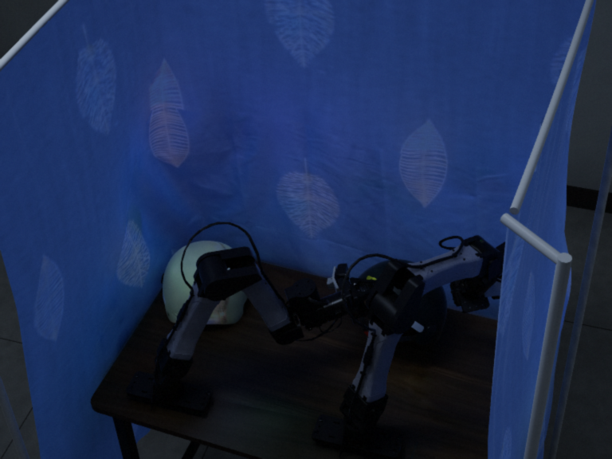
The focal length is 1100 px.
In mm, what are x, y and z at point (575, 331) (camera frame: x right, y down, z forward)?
(665, 252, 2719)

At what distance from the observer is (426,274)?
2245mm

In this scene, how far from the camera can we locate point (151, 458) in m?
3.390

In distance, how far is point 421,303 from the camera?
2.561m

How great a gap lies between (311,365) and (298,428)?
190mm

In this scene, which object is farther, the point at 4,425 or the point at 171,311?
the point at 4,425

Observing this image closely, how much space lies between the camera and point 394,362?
267.7 cm

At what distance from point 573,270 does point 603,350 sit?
37.3cm

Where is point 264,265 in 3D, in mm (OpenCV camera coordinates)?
(-111, 96, 2936)

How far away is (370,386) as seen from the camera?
92.74 inches

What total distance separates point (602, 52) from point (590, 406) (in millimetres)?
1174

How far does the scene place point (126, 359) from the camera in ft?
8.904

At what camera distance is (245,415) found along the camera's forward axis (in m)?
2.576

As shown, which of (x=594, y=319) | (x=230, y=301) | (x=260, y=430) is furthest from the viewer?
(x=594, y=319)

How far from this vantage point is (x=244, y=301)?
9.161 feet

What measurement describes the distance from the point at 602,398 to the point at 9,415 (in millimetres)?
1948

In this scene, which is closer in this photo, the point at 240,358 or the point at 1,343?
the point at 240,358

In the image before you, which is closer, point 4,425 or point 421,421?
point 421,421

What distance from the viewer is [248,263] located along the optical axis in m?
2.424

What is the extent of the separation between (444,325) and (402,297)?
565 mm

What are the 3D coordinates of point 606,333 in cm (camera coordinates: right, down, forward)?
(100.4, 34.8, 369.2)

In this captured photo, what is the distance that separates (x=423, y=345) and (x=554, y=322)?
1.157 m

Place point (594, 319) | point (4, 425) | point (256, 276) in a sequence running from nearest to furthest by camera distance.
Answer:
point (256, 276) → point (4, 425) → point (594, 319)
